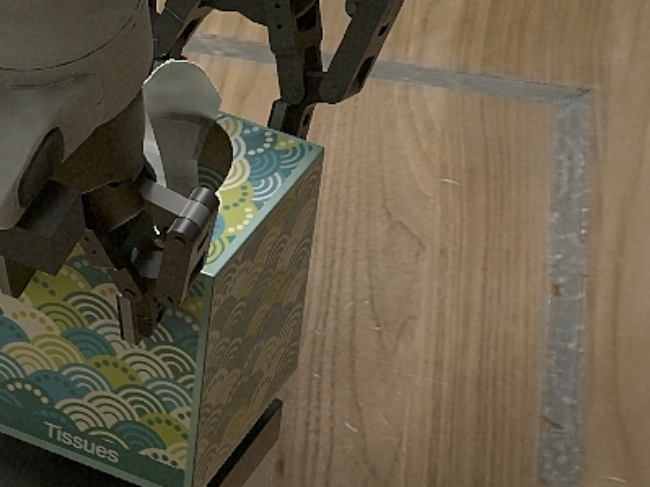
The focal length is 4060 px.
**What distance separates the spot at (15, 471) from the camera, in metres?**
approx. 1.83 m

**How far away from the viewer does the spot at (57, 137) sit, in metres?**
approx. 1.55 m

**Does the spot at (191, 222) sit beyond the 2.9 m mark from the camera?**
no

